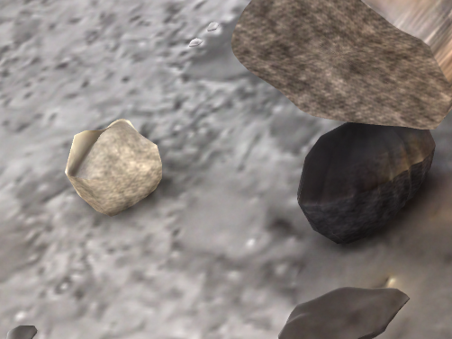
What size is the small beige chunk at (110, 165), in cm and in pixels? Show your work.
Real size ≈ 3.9 cm
Edges: (74, 188), (150, 141)
Size in the image = √((150 - 74)² + (188 - 141)²) = 89 px
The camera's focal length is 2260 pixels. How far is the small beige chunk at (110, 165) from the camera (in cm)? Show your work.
Depth = focal length · real size / size in the image = 2260 · 3.9 / 89 = 99.0 cm
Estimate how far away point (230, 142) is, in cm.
101.7
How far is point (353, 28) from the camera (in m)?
0.825
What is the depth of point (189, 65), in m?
1.068
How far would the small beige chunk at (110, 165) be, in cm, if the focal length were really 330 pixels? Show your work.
Depth = focal length · real size / size in the image = 330 · 3.9 / 89 = 14.5 cm
